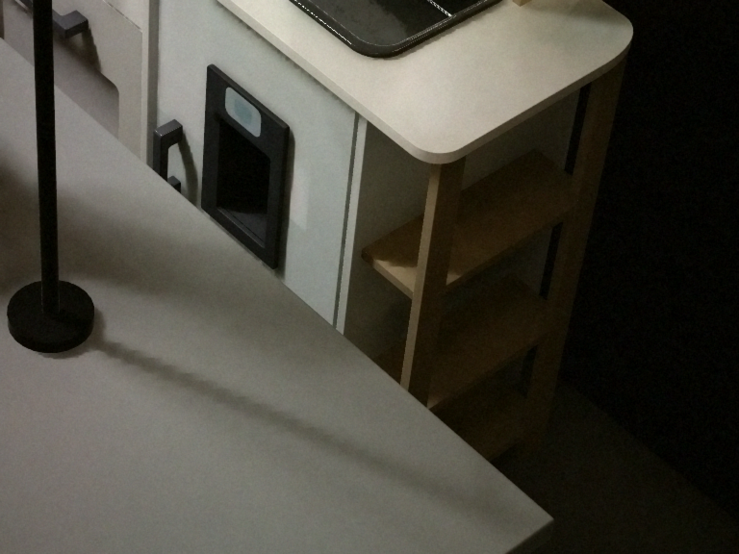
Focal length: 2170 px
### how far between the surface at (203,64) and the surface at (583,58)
0.36 meters

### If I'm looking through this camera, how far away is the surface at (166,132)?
2.05 meters

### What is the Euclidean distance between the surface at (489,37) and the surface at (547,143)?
0.23 meters

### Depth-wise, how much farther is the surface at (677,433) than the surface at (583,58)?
0.44 meters

